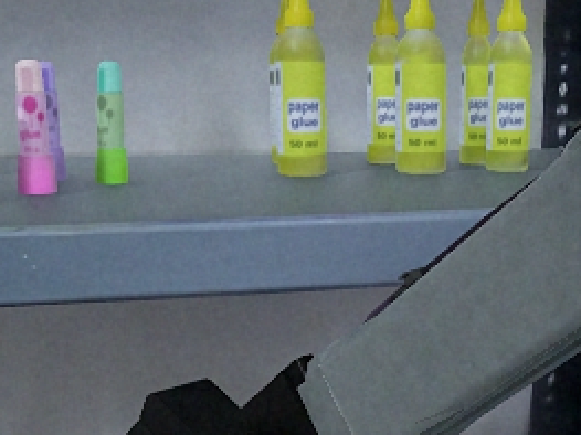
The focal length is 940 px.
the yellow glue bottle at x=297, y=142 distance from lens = 60.6 cm.
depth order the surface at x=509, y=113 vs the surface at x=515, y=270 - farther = The surface at x=509, y=113.
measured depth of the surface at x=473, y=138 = 69.2 cm.
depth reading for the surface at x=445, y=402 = 34.0 cm.
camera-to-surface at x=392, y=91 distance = 69.6 cm.
